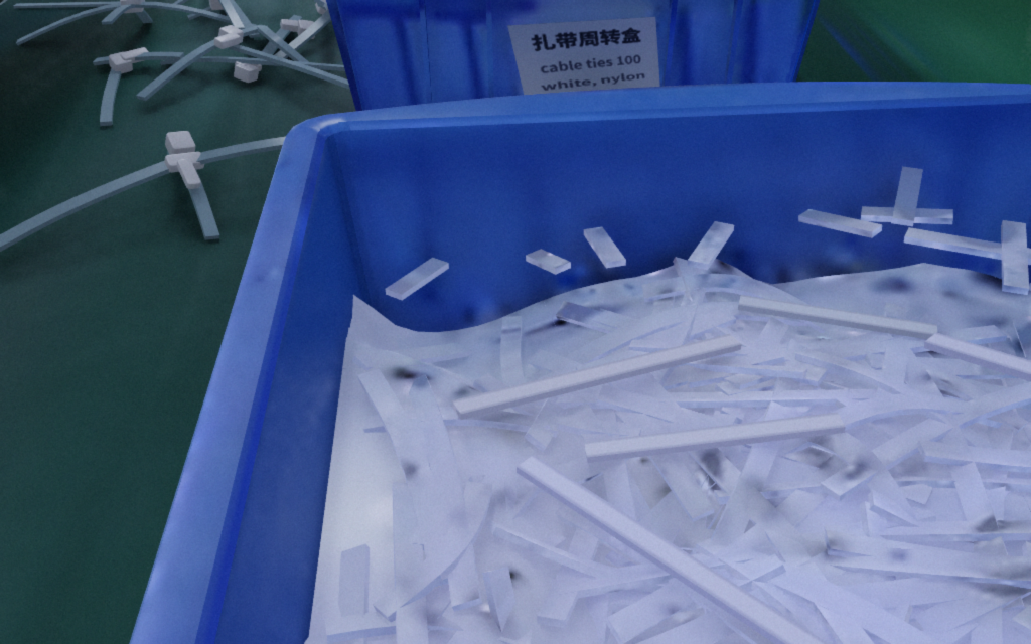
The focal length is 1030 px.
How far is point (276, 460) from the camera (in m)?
0.141
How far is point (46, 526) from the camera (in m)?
0.232
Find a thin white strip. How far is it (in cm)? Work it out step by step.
Pixel: (806, 430)
Endpoints: (585, 452), (842, 422)
Size in pixels = √((842 - 585)² + (452 - 422)²) = 259 px
Physical size ≈ 4.5 cm
Depth = focal length · physical size / size in pixels = 1030 · 4.5 / 259 = 17.9 cm
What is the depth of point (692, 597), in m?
0.158
